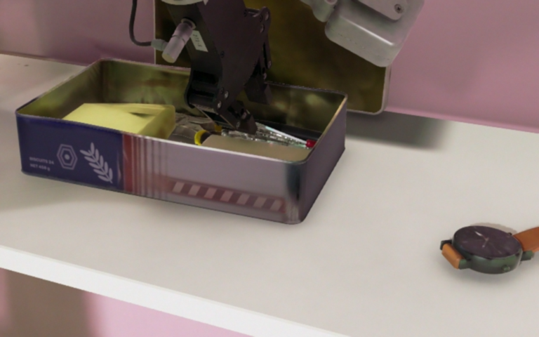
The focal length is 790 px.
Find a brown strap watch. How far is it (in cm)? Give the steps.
Position in the image: (493, 259)
Edges: (440, 249), (536, 251)
Size in pixels = √((536 - 440)² + (251 - 249)²) = 96 px
Real size ≈ 6.0 cm
Depth = focal length · real size / size in pixels = 790 · 6.0 / 96 = 49.4 cm
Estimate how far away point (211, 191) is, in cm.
54.4
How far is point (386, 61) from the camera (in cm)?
43.1
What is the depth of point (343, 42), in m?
0.433
